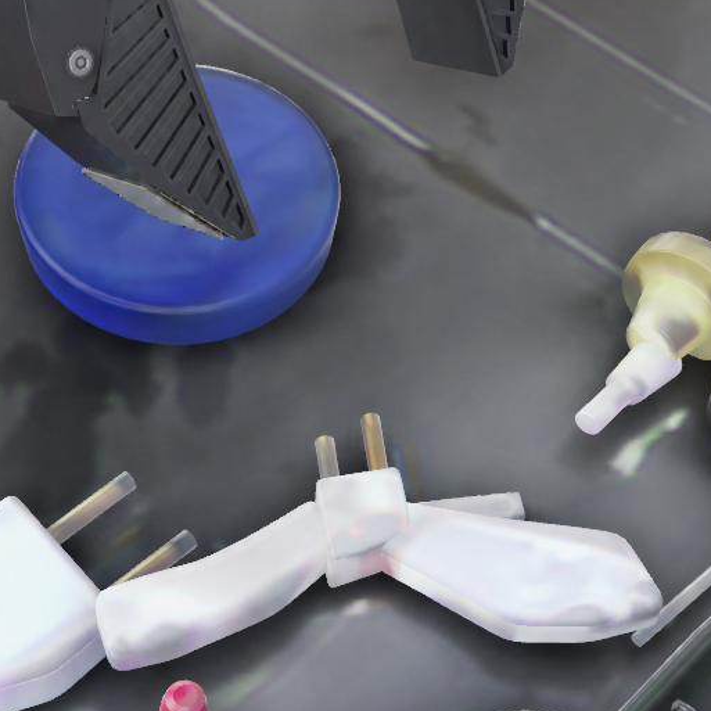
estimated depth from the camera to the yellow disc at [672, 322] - 48.1 cm
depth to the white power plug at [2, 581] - 44.4 cm
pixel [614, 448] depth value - 48.5 cm
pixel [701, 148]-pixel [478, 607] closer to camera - Pixel [478, 607]
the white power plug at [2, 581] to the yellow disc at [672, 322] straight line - 14.5 cm
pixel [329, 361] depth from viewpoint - 49.5 cm
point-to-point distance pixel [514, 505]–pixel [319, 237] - 7.4 cm
